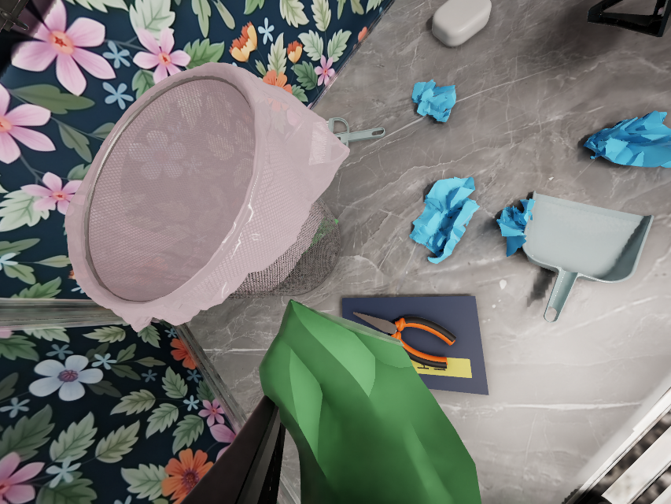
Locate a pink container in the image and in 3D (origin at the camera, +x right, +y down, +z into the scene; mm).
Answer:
(153, 203), at (-265, -70, 339)

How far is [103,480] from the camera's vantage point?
1.064 ft

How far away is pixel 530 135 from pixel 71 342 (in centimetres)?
89.0

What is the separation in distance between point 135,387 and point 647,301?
816mm

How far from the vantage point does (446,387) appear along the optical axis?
13.79 inches

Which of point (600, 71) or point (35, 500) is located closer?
point (35, 500)

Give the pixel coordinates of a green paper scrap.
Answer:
(392, 456)

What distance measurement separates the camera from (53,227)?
0.37m

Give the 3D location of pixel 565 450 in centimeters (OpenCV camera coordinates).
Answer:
(28.9, 25.1, 30.9)

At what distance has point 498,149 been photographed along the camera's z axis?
409 mm

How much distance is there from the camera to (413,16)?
1.704 ft

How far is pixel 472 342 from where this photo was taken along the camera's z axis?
1.153ft

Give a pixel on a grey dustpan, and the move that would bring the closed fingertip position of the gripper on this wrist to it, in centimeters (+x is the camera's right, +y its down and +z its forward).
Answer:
(610, 257), offset (37.1, -4.7, 23.9)

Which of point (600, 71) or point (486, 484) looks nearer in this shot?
point (486, 484)

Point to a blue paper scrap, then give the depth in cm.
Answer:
(654, 142), 31.7 cm

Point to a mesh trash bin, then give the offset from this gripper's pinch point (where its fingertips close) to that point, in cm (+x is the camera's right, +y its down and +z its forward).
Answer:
[293, 285], offset (-6.2, -0.4, 27.2)

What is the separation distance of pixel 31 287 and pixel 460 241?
0.73 metres

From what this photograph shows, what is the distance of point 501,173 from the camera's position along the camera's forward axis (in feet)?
1.31

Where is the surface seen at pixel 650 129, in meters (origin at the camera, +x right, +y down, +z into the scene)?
(0.413, -0.160, 0.327)

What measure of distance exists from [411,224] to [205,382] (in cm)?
58.6

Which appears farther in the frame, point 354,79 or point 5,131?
point 354,79

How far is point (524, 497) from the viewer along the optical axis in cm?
31.2
